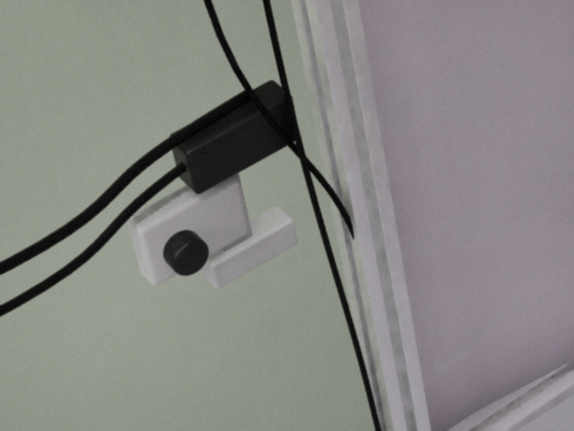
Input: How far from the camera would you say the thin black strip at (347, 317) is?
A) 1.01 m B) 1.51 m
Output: B
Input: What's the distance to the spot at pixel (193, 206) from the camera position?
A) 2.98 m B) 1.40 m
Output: B
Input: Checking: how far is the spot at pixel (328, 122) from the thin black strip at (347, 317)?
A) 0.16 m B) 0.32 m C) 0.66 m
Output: A
